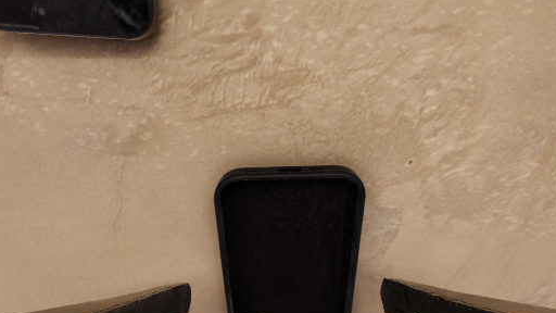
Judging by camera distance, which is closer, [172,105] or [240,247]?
[172,105]

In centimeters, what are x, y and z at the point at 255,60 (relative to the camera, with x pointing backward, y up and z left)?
(-12.3, 4.3, 1.0)

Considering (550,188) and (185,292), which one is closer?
(185,292)

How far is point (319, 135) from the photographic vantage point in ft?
0.45

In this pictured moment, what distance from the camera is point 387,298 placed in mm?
117

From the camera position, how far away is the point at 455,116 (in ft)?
0.44

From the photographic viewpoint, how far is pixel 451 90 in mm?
129

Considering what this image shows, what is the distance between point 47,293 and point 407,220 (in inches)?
9.17

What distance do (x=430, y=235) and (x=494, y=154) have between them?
0.05 meters

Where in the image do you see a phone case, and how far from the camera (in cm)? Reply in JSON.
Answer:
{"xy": [307, 301], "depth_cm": 17.0}

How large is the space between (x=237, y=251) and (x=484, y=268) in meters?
0.15

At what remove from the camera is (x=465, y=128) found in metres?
0.14

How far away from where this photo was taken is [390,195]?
148 mm

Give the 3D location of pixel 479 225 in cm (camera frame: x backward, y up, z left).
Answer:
(-15.5, -4.0, -11.5)

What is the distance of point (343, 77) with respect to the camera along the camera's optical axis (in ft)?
0.41

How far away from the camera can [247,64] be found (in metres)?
0.12

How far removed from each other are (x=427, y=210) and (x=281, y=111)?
0.10 metres
